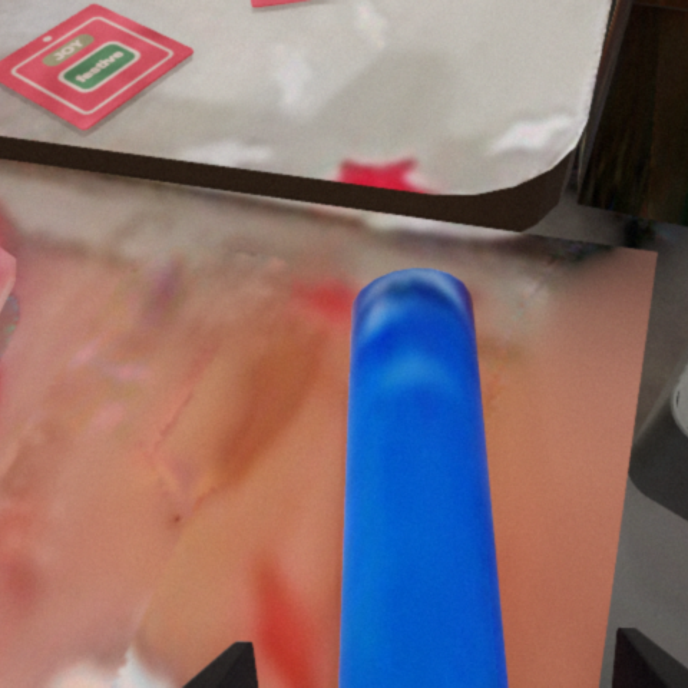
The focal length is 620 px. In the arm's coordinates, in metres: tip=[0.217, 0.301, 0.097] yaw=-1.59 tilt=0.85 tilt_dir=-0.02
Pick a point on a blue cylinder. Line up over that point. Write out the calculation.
Blue cylinder: pixel (406, 399)
Where the gripper would land: (432, 669)
Error right in the image ≈ -0.005 m
Error up in the image ≈ 0.043 m
Image right, in the arm's axes = (cos(yaw), sin(yaw)) = (cos(-1.59), sin(-1.59)) = (-0.019, -1.000)
Image up, in the arm's axes = (-sin(yaw), cos(yaw)) = (1.000, -0.019)
Move = error right × image right + error up × image up = -0.005 × (-0.019, -1.000) + 0.043 × (1.000, -0.019) = (0.043, 0.004) m
Goal = tip + move = (0.217, 0.301) + (0.043, 0.004) = (0.260, 0.305) m
Length of the move = √(0.043² + 0.004²) = 0.043 m
Lined up to begin with (within 0.02 m)? 0.043 ≥ 0.02, so no
